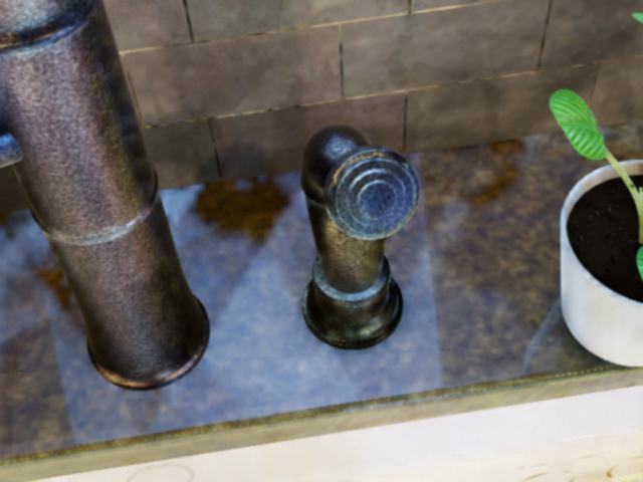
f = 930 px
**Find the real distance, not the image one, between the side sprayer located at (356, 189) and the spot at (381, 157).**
about 1.4 centimetres

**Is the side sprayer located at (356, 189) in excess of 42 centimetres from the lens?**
nope

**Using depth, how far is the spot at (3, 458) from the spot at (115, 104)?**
about 18.6 centimetres

